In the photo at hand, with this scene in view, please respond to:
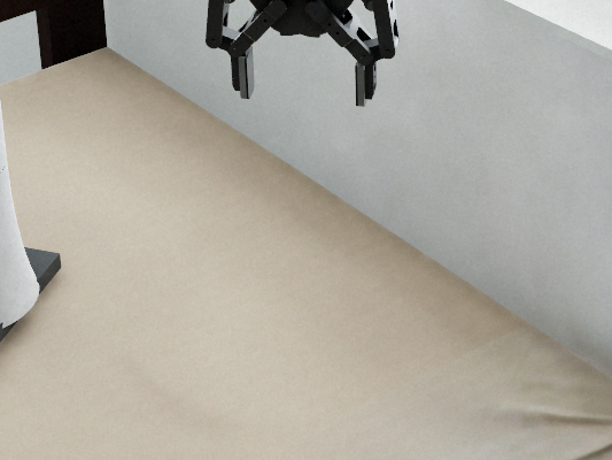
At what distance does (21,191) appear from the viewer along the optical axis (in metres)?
2.004

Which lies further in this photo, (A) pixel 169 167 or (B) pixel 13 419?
(A) pixel 169 167

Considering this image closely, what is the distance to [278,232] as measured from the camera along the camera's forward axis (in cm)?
193.9

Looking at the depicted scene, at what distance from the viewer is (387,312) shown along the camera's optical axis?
6.005ft

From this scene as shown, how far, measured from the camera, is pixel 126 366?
1761mm

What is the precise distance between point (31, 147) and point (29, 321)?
0.310m

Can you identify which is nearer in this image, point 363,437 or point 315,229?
point 363,437

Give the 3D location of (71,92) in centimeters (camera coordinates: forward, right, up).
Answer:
(217.5, -25.8, 15.1)

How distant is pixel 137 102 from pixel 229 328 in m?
0.431

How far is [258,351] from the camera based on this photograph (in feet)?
5.835

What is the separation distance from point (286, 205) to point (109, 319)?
0.825 feet

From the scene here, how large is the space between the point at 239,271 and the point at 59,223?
19.9 cm

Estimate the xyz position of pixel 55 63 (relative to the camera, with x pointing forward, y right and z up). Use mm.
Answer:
(2290, -290, 192)

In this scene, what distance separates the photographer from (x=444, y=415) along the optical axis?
170.1cm

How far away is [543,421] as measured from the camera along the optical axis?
1.695 m

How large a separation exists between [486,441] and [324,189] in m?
0.433

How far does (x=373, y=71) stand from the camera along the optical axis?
1526 mm

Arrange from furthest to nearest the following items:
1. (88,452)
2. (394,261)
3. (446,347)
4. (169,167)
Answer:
1. (169,167)
2. (394,261)
3. (446,347)
4. (88,452)

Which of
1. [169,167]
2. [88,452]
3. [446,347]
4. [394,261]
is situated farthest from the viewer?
[169,167]

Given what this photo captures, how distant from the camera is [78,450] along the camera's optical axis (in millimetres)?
1667

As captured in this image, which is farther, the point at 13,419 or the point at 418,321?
the point at 418,321

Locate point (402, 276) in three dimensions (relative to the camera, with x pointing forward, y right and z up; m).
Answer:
(1.879, 0.092, -0.044)

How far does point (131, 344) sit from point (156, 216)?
210mm
